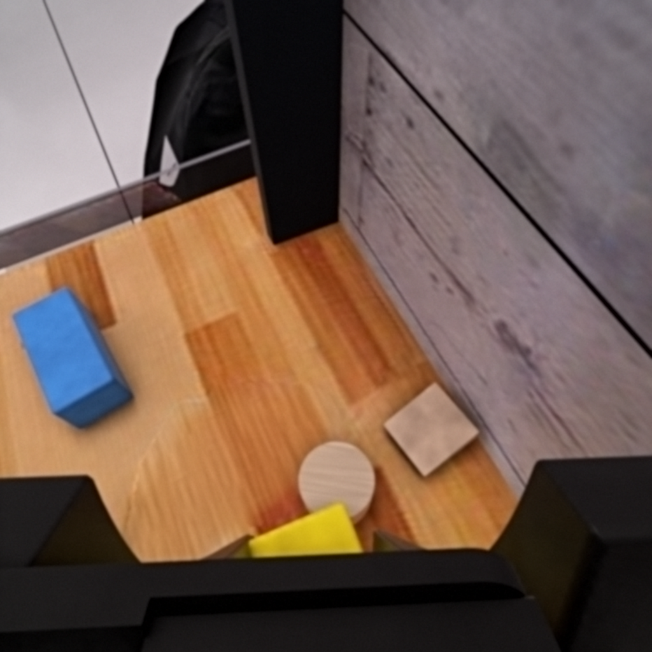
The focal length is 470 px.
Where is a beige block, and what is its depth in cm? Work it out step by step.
Position in the image: (436, 442)
Edge pixels: (409, 402), (453, 455)
Span in the image = √((453 − 409)² + (455 − 402)²) = 69 px
True span ≈ 3.0 cm
Distance = focal length × true span / span in the image = 470 × 3.0 / 69 = 20.4 cm
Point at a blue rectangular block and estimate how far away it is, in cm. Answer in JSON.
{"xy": [97, 381], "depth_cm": 21.3}
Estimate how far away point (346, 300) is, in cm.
26.2
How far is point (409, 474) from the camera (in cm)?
21.4
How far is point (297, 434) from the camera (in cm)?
22.5
